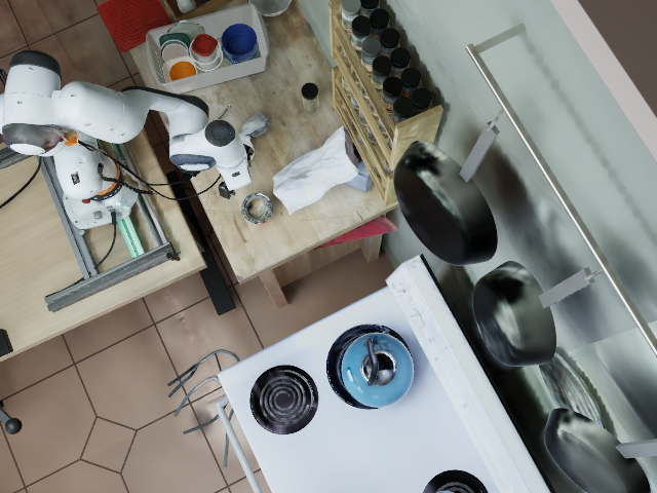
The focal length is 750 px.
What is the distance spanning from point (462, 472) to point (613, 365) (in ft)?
2.607

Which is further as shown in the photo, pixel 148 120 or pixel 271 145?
pixel 148 120

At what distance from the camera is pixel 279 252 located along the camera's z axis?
84.72 inches

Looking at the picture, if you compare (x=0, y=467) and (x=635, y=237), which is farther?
(x=0, y=467)

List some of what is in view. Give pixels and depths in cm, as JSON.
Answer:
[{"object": "small round bowl", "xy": [259, 213], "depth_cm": 214.8}, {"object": "blue cup", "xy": [244, 41], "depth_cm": 229.0}, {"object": "blue kettle", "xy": [361, 387], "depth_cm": 194.9}, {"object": "hanging frying pan", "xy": [426, 191], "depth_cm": 132.6}, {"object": "translucent case", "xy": [228, 72], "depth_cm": 221.8}, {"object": "long white paper tissue", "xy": [323, 172], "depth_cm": 206.6}]

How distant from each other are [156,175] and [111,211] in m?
0.190

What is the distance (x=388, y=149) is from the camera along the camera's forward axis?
165.0cm

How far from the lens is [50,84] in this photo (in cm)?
154.8

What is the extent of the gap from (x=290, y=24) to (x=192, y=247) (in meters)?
0.756

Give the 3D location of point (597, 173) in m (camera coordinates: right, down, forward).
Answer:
(0.373, -0.102, 1.036)

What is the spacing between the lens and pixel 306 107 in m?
2.223

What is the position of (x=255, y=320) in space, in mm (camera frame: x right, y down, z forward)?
(-296, 300, 3013)

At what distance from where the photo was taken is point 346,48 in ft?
5.307

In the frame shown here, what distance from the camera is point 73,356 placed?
2.995 meters

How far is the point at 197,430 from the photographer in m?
2.915

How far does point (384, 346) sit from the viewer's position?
196.7cm

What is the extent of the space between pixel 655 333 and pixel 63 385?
245.3 centimetres
